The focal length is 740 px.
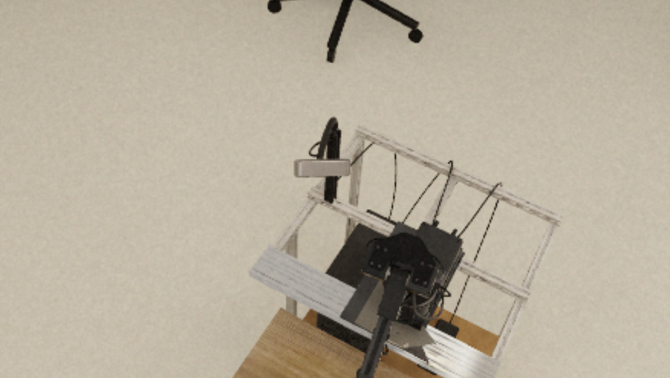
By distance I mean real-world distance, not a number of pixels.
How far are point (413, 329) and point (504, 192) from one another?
399 millimetres

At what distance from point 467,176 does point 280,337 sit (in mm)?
545

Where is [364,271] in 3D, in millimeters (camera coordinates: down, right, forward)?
(116, 42, 1051)

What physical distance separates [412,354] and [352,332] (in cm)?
47.1

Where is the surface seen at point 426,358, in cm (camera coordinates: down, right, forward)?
(30.6, 16.5, 135.4)

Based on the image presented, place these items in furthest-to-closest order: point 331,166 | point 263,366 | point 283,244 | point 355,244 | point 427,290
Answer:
point 355,244 → point 283,244 → point 263,366 → point 331,166 → point 427,290

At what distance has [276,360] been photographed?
4.449 ft

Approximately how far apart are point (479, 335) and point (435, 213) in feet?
1.863

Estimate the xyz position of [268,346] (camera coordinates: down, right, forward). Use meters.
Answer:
(0.282, -0.118, 1.371)

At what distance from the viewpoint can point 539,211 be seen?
1.568m

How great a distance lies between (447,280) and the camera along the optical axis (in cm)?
142.7

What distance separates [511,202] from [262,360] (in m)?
0.627

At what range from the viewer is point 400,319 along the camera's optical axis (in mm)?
1373

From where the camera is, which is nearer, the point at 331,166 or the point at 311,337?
the point at 331,166

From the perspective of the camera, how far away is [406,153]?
1.658 m

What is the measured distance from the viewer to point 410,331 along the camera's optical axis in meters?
1.384

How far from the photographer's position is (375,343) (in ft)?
3.493

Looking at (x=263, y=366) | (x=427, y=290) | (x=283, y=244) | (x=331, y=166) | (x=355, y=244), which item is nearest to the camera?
(x=427, y=290)

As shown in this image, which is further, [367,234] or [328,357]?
[367,234]

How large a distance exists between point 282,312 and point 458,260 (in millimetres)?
360

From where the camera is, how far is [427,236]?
1434 millimetres

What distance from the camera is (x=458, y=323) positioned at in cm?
201.8
